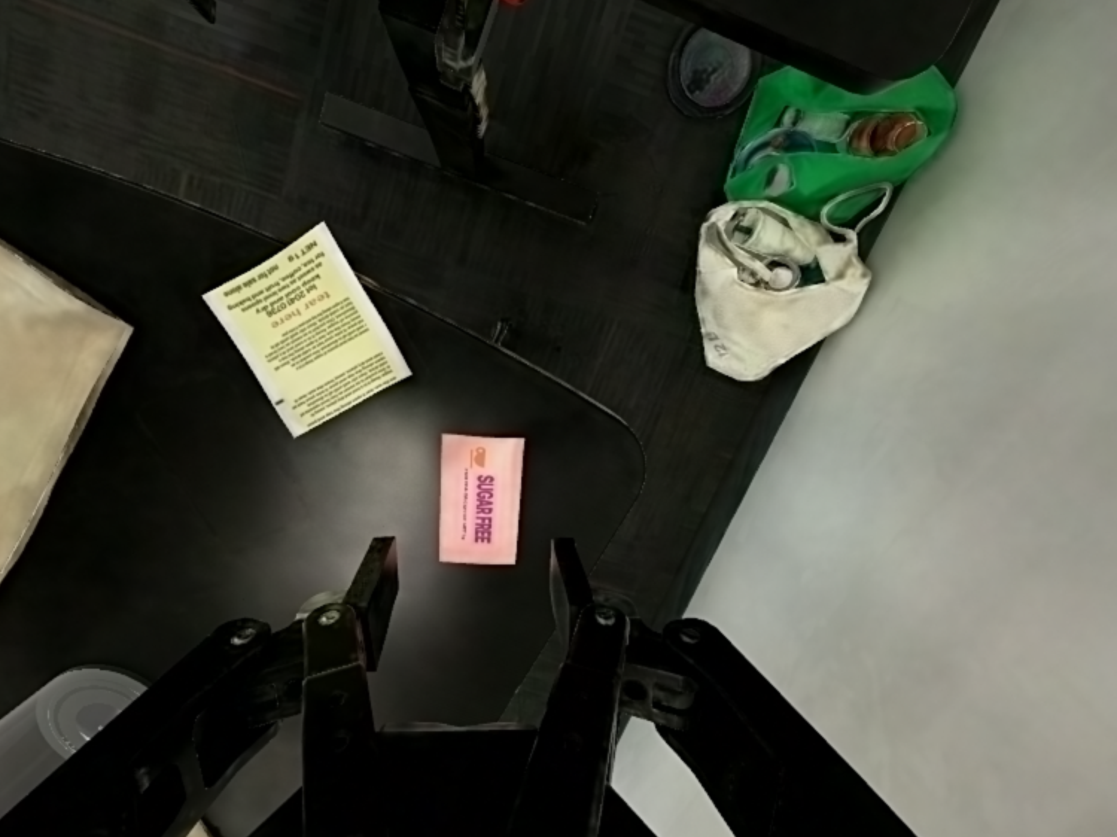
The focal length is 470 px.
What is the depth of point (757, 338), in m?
1.036
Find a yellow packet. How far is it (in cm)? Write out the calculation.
Pixel: (323, 328)
Opposite edges: (265, 262), (352, 405)
Apparent size = sqrt((352 - 265)**2 + (405 - 262)**2) = 167 px
True size ~ 6.3 cm
Depth = focal length * true size / apparent size = 470 * 6.3 / 167 = 17.7 cm
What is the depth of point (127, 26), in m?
1.004
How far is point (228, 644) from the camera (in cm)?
10.6
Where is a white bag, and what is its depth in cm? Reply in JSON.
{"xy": [799, 267], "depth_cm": 101.4}
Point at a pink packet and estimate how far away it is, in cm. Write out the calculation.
Pixel: (472, 468)
Opposite edges: (440, 497), (519, 502)
Apparent size = sqrt((519 - 440)**2 + (502 - 497)**2) = 79 px
True size ~ 3.5 cm
Depth = focal length * true size / apparent size = 470 * 3.5 / 79 = 20.8 cm
